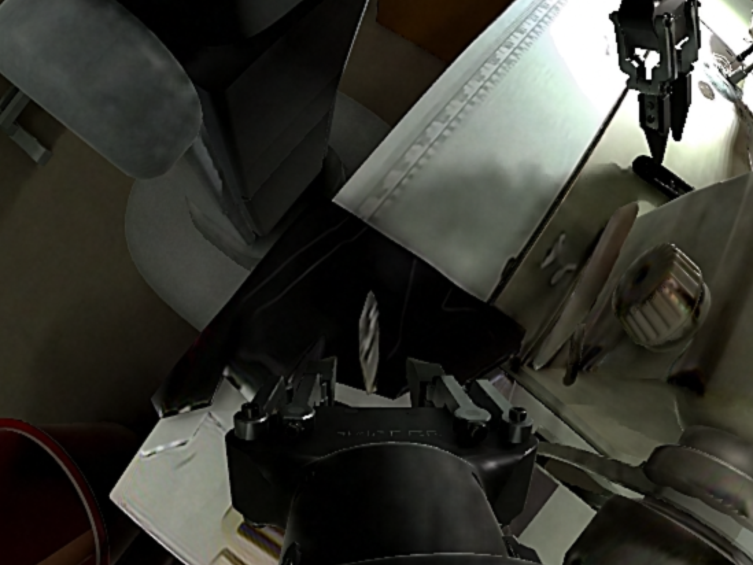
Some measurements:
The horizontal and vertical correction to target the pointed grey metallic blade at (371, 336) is 1 mm to the right and 9 mm up.
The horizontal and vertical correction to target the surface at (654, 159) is 215 mm to the right and 138 mm up.
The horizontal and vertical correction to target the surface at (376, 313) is 4 mm to the right and 22 mm up.
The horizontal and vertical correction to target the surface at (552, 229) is 129 mm to the right and 77 mm up.
